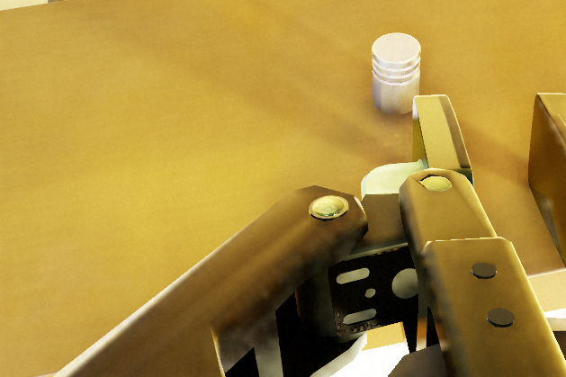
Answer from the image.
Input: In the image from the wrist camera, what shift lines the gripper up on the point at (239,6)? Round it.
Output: Left 0.06 meters and up 0.01 meters
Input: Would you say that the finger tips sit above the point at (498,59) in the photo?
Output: No
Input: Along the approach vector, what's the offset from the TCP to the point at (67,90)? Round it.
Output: 0.04 meters
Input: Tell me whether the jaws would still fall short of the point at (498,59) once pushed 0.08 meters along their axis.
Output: No
